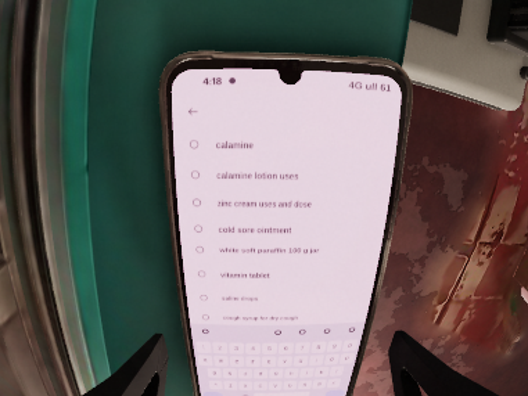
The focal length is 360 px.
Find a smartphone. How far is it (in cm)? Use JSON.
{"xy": [245, 274], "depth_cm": 12.2}
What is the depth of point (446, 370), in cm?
9.1
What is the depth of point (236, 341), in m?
0.134
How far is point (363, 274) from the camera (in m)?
0.123
